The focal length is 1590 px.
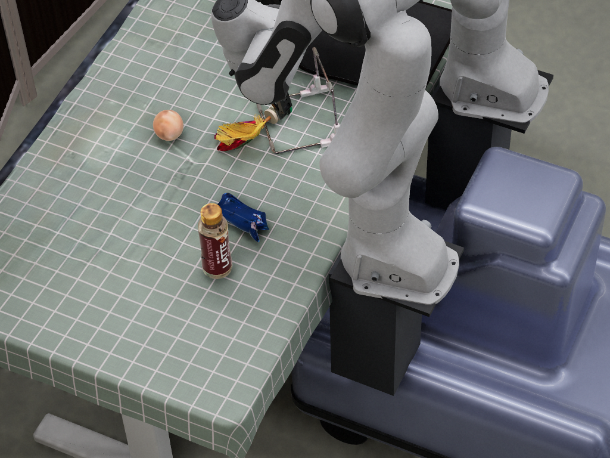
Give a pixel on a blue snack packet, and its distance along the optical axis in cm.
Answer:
[245, 222], 304.7 cm

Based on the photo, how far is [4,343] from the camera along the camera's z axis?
293.4 centimetres

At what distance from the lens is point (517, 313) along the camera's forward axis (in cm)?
317.0

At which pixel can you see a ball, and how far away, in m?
[169,128], 3.186 m

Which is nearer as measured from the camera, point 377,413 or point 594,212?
point 594,212

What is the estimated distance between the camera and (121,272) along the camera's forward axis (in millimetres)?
3019

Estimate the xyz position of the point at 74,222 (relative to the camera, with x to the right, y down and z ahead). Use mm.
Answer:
(-451, -12, 3099)

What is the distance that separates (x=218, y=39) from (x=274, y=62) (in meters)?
0.196

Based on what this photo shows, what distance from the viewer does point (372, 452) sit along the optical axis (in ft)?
11.806

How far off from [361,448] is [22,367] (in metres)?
0.949

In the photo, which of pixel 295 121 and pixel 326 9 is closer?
pixel 326 9

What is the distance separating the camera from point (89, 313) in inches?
116.59

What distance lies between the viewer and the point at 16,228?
3094 millimetres

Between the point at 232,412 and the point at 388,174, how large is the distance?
50.7 centimetres

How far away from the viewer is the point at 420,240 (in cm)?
292.7

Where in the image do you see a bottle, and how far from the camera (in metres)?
(218,246), 2.926 metres

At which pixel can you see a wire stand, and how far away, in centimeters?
(317, 90), 328.8 centimeters

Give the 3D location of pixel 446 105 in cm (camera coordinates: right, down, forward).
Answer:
(29.1, -25.4, 325.8)

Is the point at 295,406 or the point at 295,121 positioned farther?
the point at 295,406

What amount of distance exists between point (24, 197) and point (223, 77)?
1.641 ft

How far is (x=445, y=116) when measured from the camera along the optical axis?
3.307 metres
